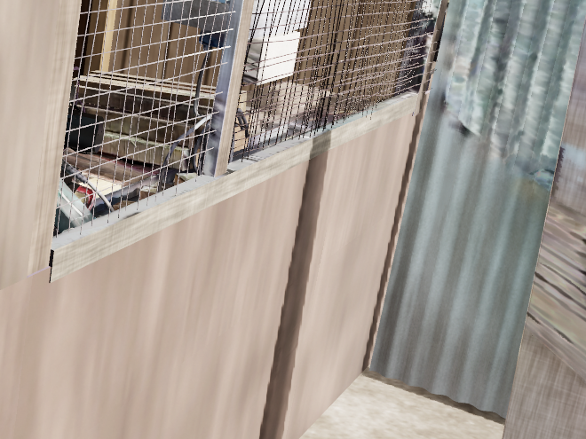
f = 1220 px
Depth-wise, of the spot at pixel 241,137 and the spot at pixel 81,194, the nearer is the spot at pixel 81,194.
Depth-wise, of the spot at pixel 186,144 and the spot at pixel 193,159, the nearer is the spot at pixel 193,159.
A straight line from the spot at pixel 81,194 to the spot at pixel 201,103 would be 0.52 meters long.
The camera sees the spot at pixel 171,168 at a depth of 2.94 meters.
